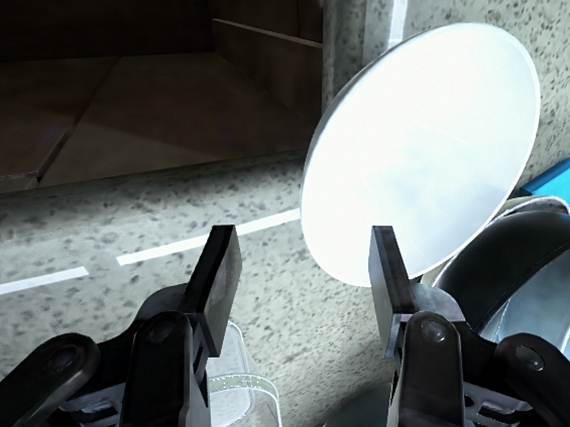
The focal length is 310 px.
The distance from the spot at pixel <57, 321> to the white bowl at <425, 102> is 234 mm.
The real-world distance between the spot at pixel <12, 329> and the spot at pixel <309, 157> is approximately 182 mm.
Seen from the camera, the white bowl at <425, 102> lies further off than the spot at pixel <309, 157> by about 52 mm.
